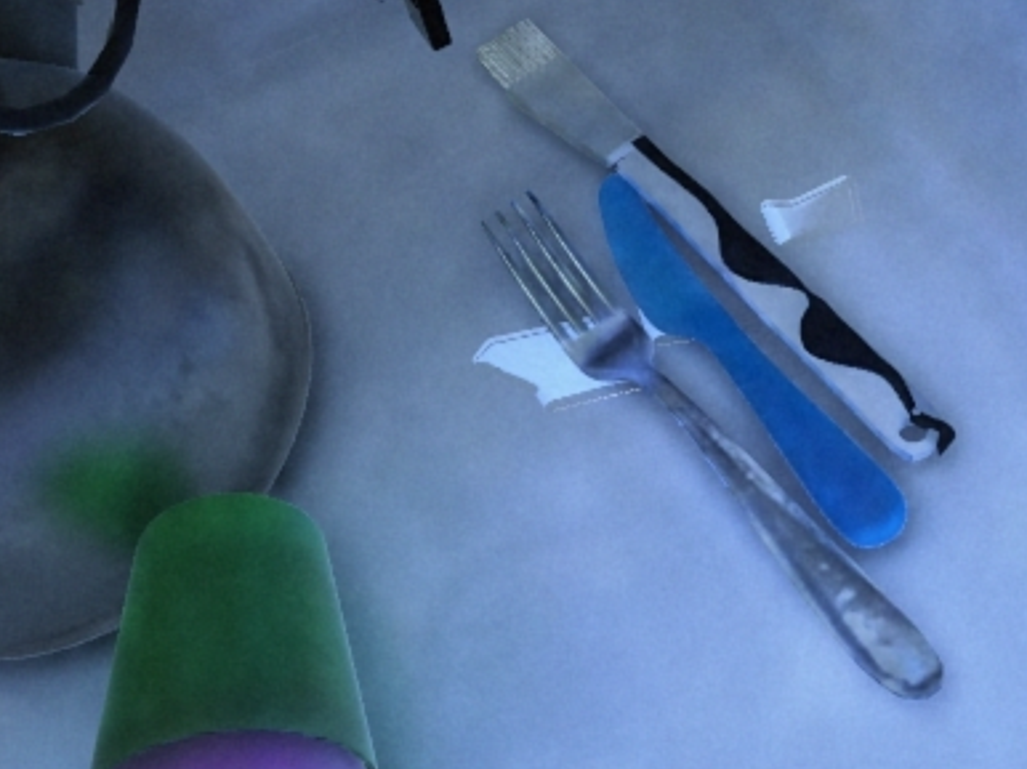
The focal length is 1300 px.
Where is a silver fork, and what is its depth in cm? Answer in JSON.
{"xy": [866, 605], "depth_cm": 37.4}
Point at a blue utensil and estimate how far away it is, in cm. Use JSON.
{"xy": [823, 464], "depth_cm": 39.2}
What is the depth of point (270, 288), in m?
0.441
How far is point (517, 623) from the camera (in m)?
0.399
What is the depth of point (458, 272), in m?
0.482
